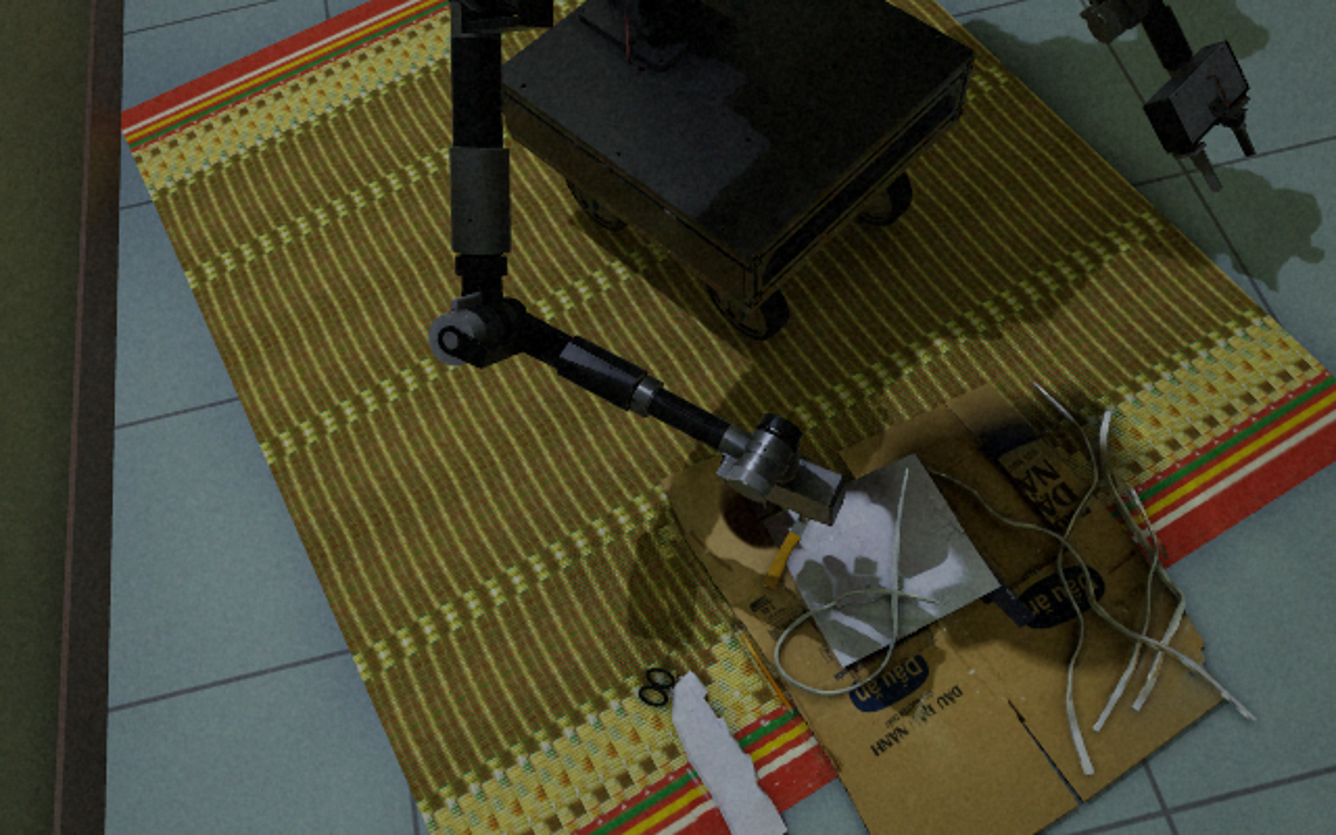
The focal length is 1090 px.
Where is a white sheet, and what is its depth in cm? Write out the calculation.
Pixel: (863, 562)
Opposite edges: (808, 609), (953, 515)
Apparent size = sqrt((953 - 808)**2 + (609 - 515)**2) = 173 px
Real size ~ 27.2 cm
Depth = focal length * real size / apparent size = 1090 * 27.2 / 173 = 171.4 cm
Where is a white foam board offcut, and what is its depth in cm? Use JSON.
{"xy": [742, 785], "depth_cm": 151.1}
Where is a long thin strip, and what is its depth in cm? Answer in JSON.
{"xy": [1059, 562], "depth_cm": 161.2}
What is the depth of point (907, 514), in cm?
167.8
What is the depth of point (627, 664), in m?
1.612
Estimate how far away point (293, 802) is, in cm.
155.9
